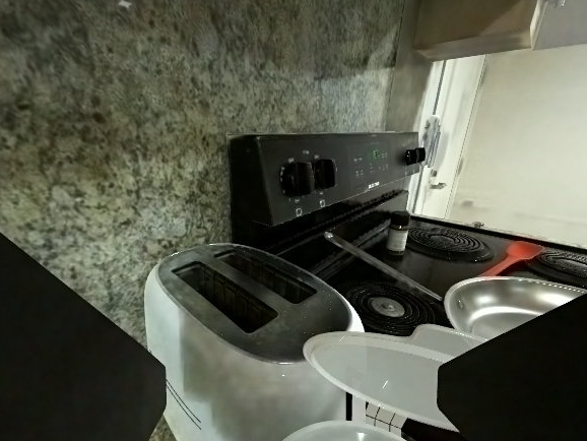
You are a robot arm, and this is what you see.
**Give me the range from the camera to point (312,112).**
58.2 cm

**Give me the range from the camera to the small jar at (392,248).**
69.9 cm

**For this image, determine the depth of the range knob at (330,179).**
47.8 cm

